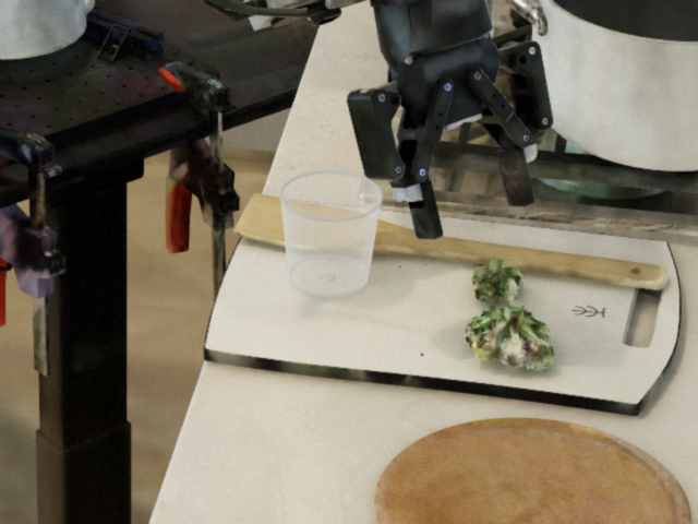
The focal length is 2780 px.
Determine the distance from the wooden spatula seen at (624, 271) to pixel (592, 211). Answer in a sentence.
Taking depth into account, the wooden spatula seen at (624, 271) and pixel (592, 211) are 0.11 meters apart.
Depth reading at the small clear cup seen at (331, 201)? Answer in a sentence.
From the viewpoint of this photo, the small clear cup seen at (331, 201) is 1.90 meters away.
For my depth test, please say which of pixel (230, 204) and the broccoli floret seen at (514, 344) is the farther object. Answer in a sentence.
Of pixel (230, 204) and the broccoli floret seen at (514, 344), the more remote from the camera is pixel (230, 204).
